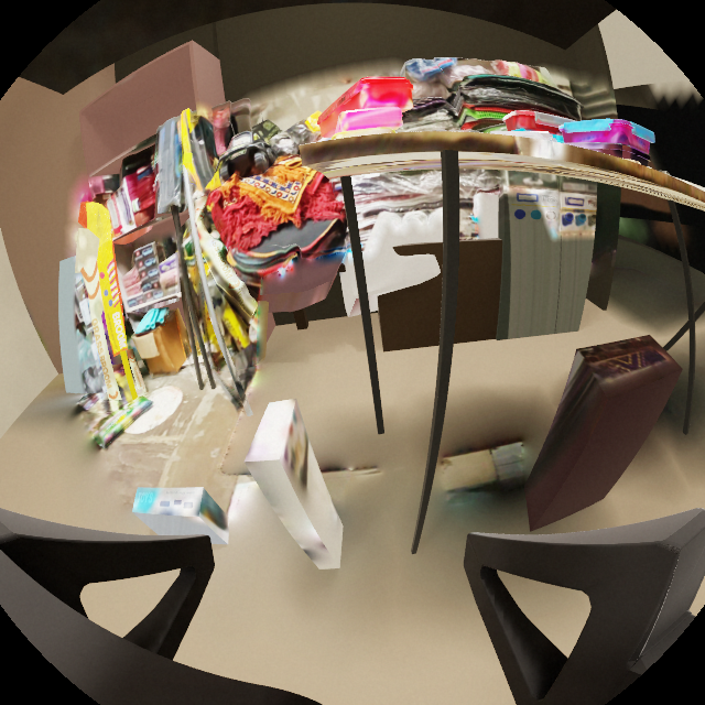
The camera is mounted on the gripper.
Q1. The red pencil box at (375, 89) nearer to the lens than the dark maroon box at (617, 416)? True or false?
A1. true

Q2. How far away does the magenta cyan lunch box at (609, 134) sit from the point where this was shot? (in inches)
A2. 11.0in

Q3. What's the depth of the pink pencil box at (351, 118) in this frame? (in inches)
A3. 10.8in

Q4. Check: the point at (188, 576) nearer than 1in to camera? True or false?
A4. false

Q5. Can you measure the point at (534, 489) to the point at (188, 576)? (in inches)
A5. 30.7in

